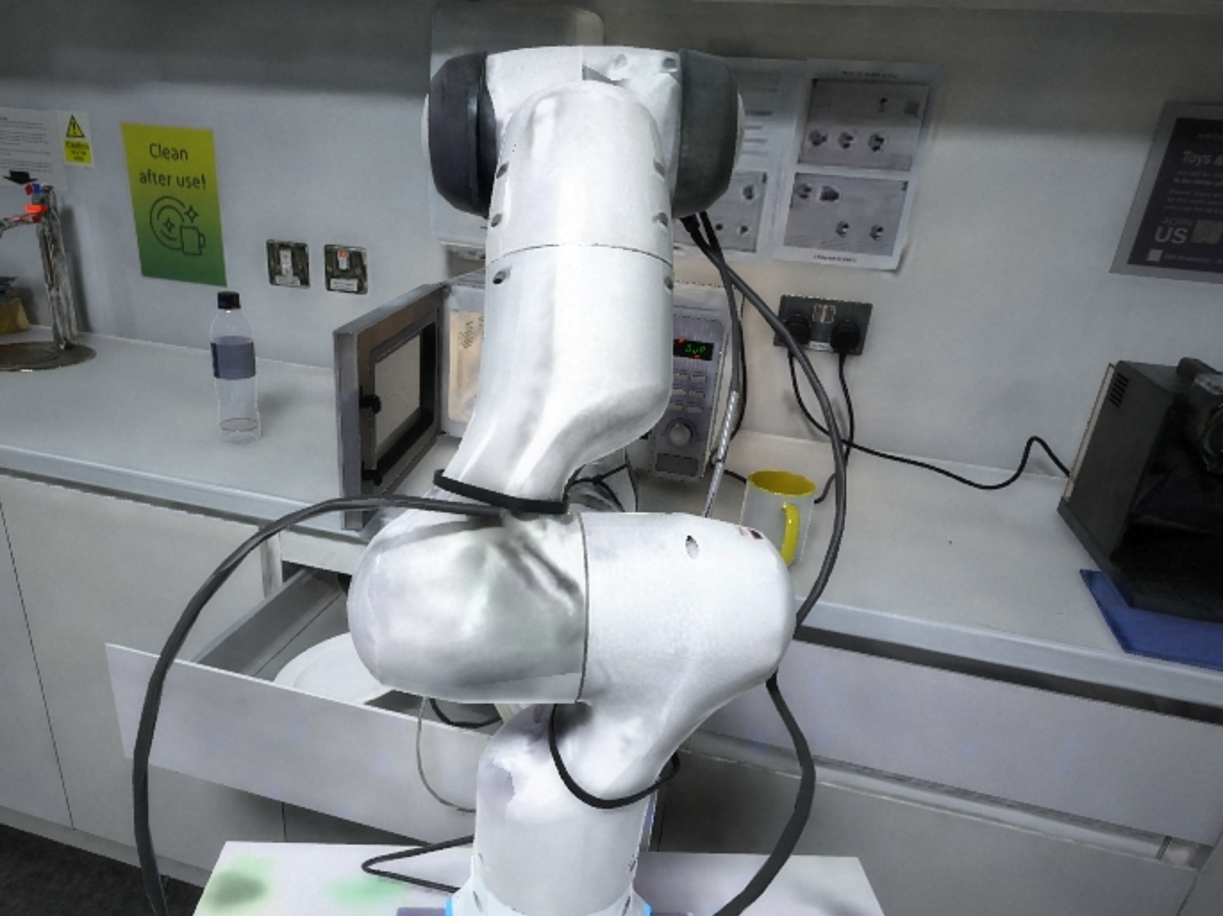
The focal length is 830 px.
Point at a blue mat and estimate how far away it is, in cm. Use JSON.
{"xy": [1170, 641], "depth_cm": 90.0}
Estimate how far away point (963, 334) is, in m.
1.326
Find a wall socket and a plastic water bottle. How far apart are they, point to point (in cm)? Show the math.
Wall socket: at (791, 306), depth ≈ 137.9 cm
Plastic water bottle: at (227, 347), depth ≈ 120.3 cm
Offset in the image plane ≈ 87.8 cm
Depth offset = 137.9 - 120.3 = 17.6 cm
Straight-line distance = √(offset in the image plane² + depth offset²) = √(87.8² + 17.6²) = 89.5 cm
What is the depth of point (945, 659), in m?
1.213
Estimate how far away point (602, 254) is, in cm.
43.3
